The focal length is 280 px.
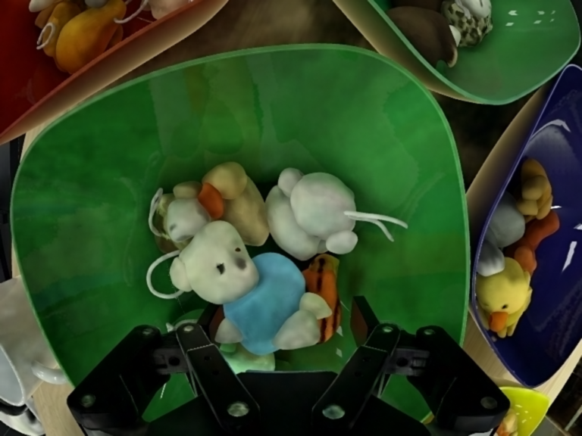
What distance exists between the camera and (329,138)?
136 mm

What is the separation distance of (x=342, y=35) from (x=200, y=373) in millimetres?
203

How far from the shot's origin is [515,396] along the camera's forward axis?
0.578ft

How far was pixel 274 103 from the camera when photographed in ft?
0.373

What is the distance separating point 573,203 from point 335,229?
25.0cm

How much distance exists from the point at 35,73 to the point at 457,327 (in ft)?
0.990

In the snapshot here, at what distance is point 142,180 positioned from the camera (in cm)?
13.8

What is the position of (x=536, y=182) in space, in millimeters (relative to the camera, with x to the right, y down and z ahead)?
(163, -24, 134)

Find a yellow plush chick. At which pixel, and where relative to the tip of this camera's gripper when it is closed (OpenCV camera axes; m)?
(502, 309), offset (0.133, 0.003, -0.033)

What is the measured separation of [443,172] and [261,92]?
0.264 feet

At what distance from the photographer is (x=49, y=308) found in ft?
0.311

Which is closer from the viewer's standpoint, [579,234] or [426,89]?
[426,89]

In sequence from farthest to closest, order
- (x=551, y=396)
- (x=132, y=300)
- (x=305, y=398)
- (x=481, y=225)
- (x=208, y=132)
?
1. (x=551, y=396)
2. (x=132, y=300)
3. (x=208, y=132)
4. (x=481, y=225)
5. (x=305, y=398)

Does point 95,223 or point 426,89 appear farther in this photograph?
point 95,223

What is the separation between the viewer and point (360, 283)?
16.4cm

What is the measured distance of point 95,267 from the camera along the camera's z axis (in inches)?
4.99

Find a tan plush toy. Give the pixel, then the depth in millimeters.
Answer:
(242, 202), 142 millimeters

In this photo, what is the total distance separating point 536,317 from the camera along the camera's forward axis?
170mm

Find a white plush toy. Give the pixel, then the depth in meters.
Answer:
(305,224), 0.131 meters

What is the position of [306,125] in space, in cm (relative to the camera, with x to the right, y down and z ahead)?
(0.8, -4.5, 13.0)
